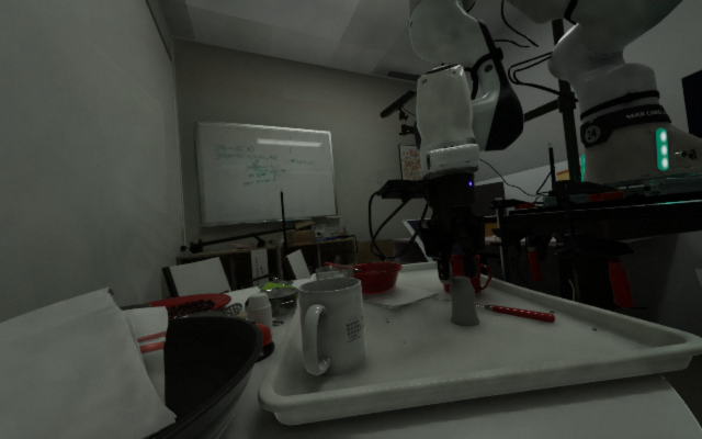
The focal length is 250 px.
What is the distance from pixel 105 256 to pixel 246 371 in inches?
41.71

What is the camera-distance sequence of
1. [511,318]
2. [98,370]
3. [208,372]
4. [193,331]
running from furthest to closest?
[511,318], [193,331], [208,372], [98,370]

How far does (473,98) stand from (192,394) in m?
0.638

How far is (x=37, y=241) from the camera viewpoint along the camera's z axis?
1.999ft

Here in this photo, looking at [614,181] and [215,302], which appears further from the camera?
[215,302]

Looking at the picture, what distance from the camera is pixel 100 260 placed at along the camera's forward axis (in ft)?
2.839

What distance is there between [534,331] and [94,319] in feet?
1.719

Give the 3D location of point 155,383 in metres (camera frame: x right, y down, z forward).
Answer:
(-0.190, 0.159, 0.242)

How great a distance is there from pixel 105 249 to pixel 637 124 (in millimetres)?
1525

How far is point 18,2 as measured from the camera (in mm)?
599

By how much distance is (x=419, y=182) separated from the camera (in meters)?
0.439

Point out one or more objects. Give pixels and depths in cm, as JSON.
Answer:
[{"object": "mug", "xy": [330, 322], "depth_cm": 28.2}, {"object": "knife", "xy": [508, 311], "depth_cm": 41.3}, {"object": "grey shaker", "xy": [463, 304], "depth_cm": 39.0}]

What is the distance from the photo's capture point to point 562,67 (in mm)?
590

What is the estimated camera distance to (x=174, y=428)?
5.86 inches

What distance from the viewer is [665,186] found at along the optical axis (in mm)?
404

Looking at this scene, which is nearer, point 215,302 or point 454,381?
point 454,381

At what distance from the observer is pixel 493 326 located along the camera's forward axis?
1.238ft

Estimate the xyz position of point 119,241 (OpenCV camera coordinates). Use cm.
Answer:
(-93.4, 9.1, 100.2)
